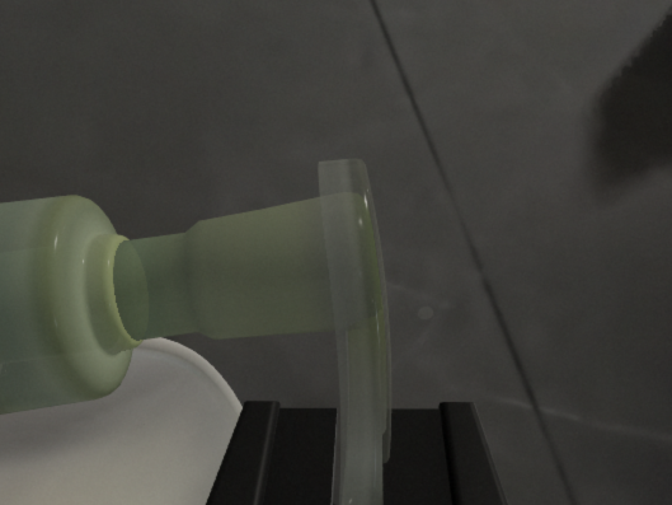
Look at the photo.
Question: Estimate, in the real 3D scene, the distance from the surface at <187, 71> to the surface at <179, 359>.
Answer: 27.4 centimeters

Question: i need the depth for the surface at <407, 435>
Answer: 8.8 centimeters

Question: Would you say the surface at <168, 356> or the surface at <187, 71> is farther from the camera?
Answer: The surface at <187, 71>

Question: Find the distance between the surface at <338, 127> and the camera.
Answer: 53.1 centimeters

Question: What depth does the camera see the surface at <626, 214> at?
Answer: 47.4 centimeters

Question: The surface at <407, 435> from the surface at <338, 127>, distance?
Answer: 45.8 centimeters

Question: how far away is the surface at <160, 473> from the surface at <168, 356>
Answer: 8.2 centimeters

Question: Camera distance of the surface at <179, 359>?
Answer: 37.9 centimeters

